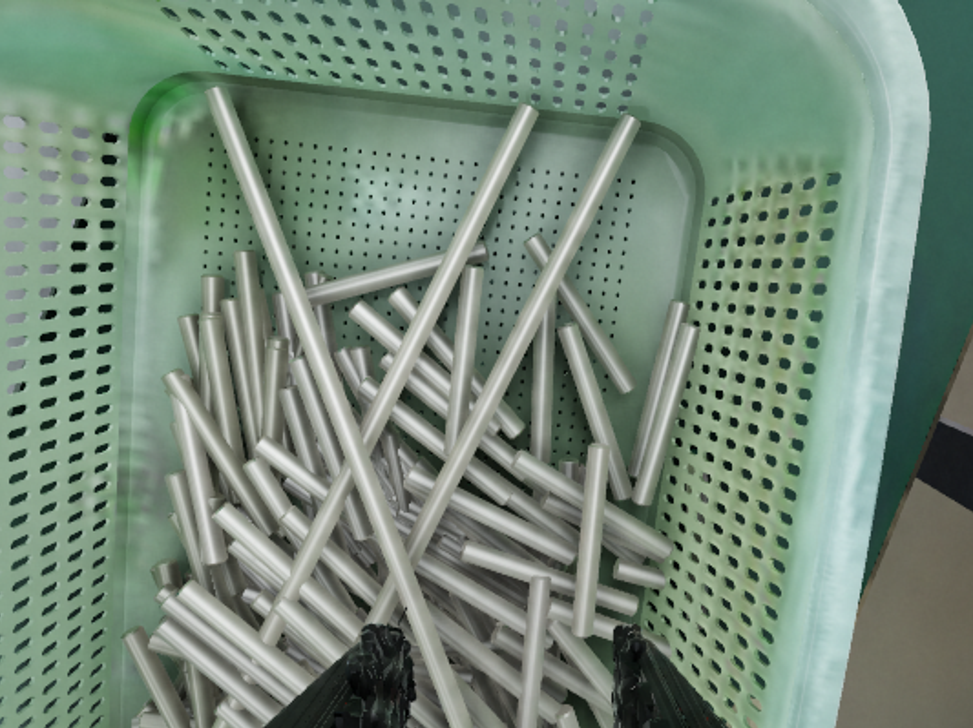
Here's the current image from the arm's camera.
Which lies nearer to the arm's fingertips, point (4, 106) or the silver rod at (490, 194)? The silver rod at (490, 194).
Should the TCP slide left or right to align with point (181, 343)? Left.
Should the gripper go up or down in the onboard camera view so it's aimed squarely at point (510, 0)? Up.
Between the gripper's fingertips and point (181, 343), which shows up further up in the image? Point (181, 343).
